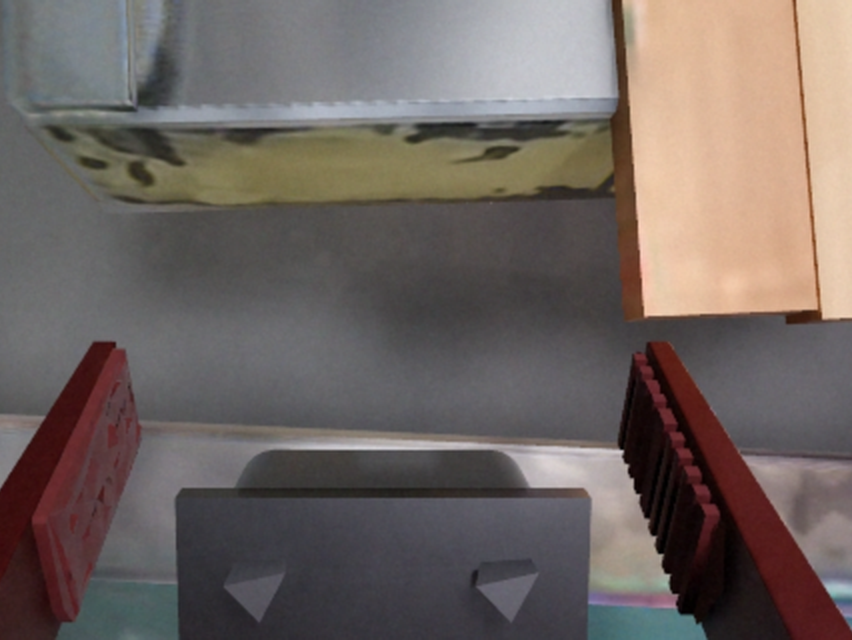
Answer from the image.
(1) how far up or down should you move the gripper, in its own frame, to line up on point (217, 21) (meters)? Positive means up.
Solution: 0.041
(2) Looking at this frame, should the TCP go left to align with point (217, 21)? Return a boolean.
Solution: true
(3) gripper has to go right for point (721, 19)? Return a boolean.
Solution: true
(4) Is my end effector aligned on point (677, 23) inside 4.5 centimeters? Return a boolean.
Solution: false
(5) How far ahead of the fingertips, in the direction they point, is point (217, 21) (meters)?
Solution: 0.116
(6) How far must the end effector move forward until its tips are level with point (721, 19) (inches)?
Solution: 4.5
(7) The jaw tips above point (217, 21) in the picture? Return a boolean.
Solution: false
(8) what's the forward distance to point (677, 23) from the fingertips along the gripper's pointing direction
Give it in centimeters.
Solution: 11.3
